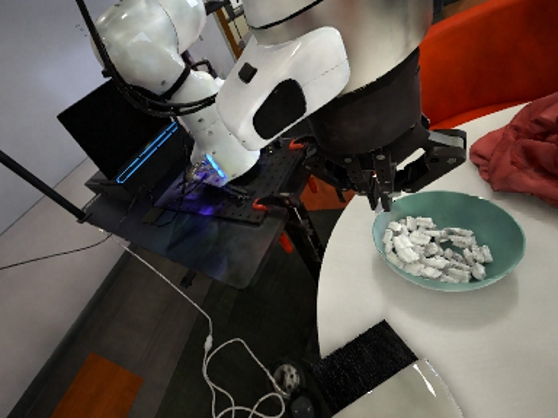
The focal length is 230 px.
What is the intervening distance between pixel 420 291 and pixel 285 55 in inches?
16.36

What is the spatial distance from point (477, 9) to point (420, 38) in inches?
47.43

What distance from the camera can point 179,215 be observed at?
65.8cm

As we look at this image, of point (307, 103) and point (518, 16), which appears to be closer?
point (307, 103)

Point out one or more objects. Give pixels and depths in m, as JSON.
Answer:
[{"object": "green bowl", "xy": [452, 211], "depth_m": 0.449}]

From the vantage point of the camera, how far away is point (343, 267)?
47.6 centimetres

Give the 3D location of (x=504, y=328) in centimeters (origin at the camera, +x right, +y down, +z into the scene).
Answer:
(27.9, 15.3, 35.3)

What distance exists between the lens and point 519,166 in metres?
0.454

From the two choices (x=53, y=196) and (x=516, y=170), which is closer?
(x=516, y=170)

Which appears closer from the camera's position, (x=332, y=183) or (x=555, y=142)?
(x=332, y=183)

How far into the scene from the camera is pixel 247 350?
115.1 centimetres

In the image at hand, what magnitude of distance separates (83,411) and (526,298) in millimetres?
1982

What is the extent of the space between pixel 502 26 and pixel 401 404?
4.072 ft

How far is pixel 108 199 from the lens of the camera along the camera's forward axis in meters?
0.974

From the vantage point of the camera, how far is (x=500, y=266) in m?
0.379

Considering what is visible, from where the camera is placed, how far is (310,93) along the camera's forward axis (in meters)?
0.128

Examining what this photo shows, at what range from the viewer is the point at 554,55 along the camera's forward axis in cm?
94.9

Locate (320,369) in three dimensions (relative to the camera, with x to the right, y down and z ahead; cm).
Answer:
(5.4, 23.8, 36.2)
